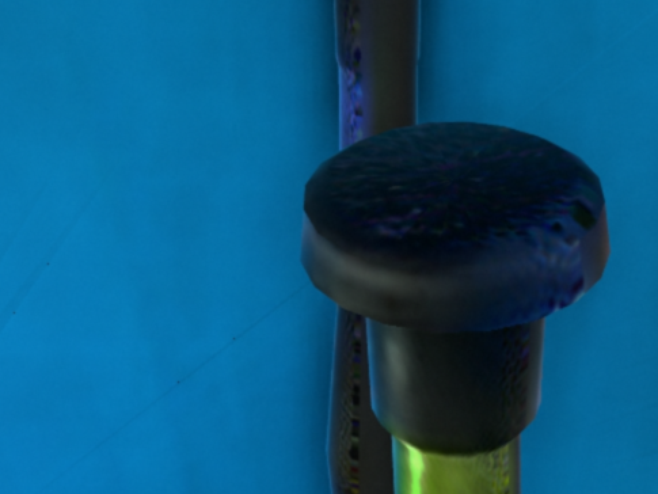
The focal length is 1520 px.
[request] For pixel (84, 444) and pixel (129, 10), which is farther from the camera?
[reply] pixel (84, 444)
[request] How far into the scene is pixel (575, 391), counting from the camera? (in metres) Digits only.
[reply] 0.161
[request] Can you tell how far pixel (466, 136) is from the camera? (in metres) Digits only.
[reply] 0.090
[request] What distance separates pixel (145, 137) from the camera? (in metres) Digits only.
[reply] 0.150
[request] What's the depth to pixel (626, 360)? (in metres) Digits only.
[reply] 0.159
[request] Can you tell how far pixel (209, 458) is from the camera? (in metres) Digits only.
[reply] 0.169
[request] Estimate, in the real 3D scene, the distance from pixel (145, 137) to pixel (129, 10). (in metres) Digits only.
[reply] 0.013
